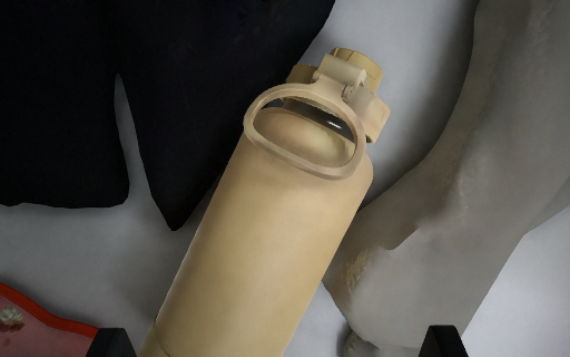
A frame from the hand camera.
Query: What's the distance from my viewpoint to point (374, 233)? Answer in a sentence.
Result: The range from the camera to point (374, 233) is 25.8 cm.
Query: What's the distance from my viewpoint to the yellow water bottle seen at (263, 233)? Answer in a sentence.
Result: The range from the camera to the yellow water bottle seen at (263, 233) is 20.5 cm.
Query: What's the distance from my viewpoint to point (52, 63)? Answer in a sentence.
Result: The range from the camera to point (52, 63) is 24.1 cm.
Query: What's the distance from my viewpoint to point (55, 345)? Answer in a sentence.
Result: The range from the camera to point (55, 345) is 29.8 cm.
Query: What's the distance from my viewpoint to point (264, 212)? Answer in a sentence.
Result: The range from the camera to point (264, 212) is 20.4 cm.
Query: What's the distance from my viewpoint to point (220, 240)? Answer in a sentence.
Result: The range from the camera to point (220, 240) is 21.4 cm.
